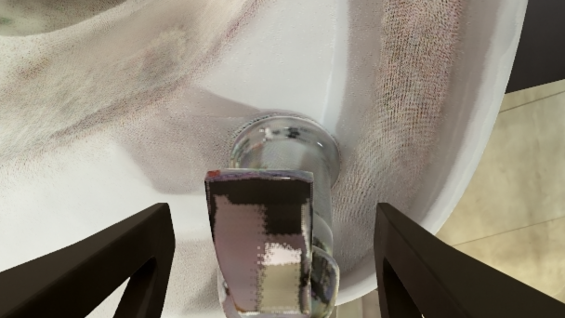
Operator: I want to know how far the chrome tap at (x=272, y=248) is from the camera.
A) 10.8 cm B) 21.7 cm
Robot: A) 10.8 cm
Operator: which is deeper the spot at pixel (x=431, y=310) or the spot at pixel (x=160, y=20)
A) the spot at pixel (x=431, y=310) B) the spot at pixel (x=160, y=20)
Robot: B) the spot at pixel (x=160, y=20)
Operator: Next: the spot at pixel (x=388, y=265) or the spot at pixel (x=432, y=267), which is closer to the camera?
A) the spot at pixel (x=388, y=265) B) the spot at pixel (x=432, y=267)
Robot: B) the spot at pixel (x=432, y=267)
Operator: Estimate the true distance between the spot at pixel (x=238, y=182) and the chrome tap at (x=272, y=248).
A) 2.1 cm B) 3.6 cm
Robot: A) 2.1 cm
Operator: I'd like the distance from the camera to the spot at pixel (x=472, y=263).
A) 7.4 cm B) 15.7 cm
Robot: A) 7.4 cm
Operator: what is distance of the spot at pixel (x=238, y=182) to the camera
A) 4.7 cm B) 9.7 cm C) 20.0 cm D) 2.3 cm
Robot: B) 9.7 cm
